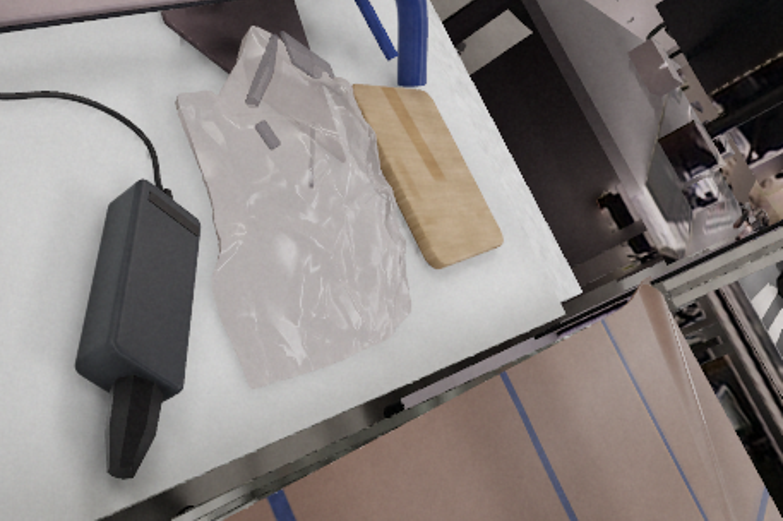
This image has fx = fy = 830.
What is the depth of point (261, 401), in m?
0.453
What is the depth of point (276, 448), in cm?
153.5
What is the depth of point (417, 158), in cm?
74.9
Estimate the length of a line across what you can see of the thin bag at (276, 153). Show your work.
Physical size ~ 22.5 cm
Edge pixels: (244, 37), (336, 361)
Size in pixels = sqrt((336 - 244)**2 + (361 - 37)**2) = 337 px
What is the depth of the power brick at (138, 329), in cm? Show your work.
Physical size ~ 4.8 cm
Edge pixels: (84, 318), (188, 340)
Size in pixels = sqrt((188 - 84)**2 + (340 - 318)**2) = 106 px
Depth = focal length * physical size / size in pixels = 830 * 4.8 / 106 = 37.6 cm
